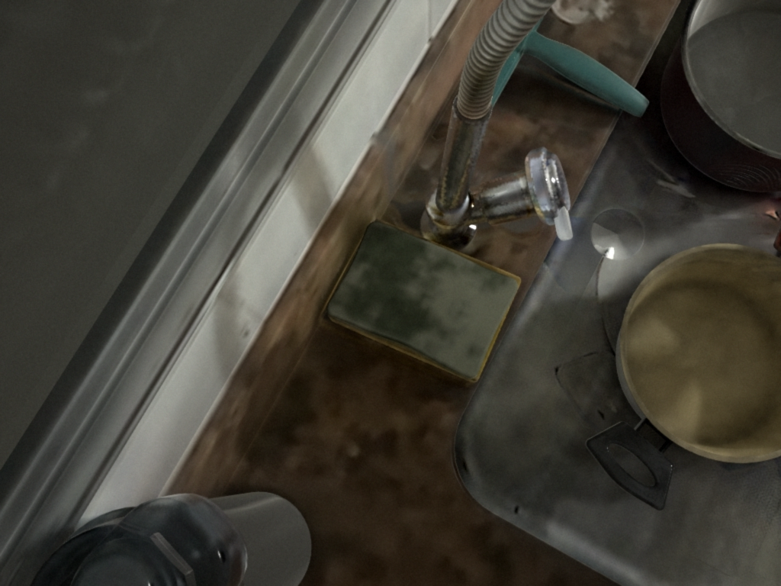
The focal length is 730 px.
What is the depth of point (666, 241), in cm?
64.6
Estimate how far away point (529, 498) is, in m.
0.603
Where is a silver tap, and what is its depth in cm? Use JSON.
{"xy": [512, 200], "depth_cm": 46.1}
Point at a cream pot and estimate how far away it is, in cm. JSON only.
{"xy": [695, 333], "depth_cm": 62.3}
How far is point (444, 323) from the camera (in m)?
0.461
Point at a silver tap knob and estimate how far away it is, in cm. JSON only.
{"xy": [557, 197], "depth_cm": 45.0}
